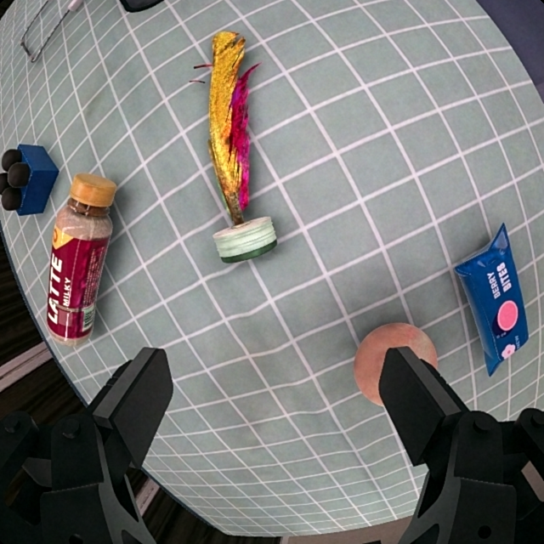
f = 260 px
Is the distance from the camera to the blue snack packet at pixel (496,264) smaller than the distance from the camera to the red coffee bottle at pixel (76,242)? Yes.
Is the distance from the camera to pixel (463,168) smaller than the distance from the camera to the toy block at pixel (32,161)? Yes.
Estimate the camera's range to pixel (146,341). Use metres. 0.240
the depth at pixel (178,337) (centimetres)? 23.1
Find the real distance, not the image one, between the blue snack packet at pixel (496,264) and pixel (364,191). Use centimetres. 11.2
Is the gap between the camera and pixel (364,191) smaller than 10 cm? No.
